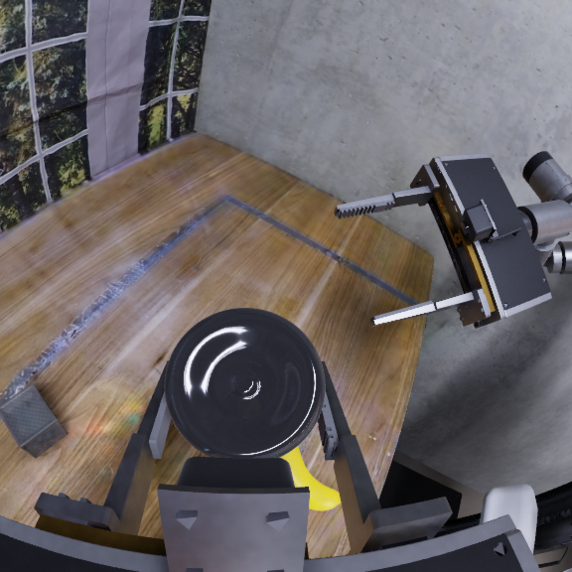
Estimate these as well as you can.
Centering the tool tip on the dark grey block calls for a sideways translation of 22.0 cm to the left.
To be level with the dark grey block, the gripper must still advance 6.8 cm.
